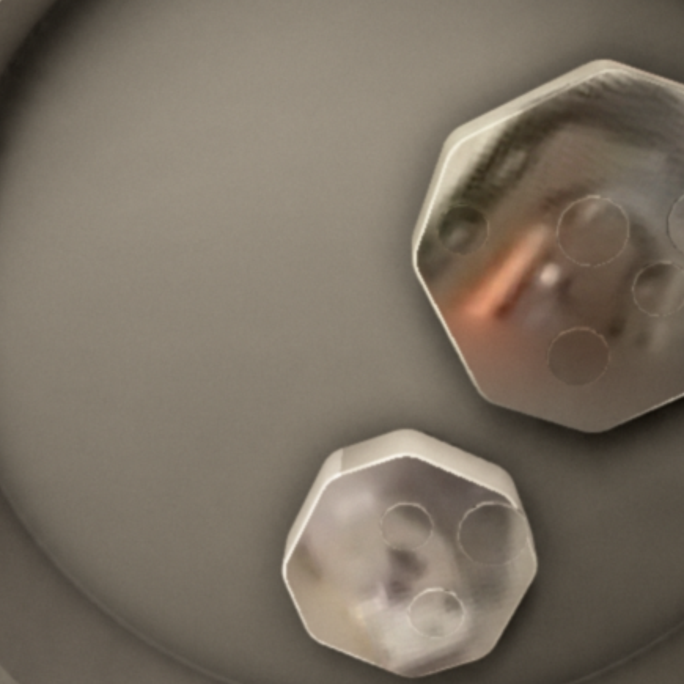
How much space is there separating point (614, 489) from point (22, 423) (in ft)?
0.14

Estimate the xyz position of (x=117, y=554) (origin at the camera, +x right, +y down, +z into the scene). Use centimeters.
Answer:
(-1.7, 1.6, 9.1)

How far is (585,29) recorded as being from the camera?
0.251 ft

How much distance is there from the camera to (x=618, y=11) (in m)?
0.08

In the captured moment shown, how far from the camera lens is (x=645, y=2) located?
76mm

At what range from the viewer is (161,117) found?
8.0cm

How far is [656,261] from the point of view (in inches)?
2.99

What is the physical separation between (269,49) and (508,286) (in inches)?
0.86

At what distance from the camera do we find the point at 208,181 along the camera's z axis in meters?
0.08

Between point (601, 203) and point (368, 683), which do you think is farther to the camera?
point (368, 683)

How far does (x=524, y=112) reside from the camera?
73 millimetres

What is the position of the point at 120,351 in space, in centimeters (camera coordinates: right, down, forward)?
(-1.6, 0.1, 8.6)

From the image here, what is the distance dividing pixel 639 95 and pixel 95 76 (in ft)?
0.12

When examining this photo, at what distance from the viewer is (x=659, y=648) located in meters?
0.09

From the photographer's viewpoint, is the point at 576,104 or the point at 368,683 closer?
the point at 576,104
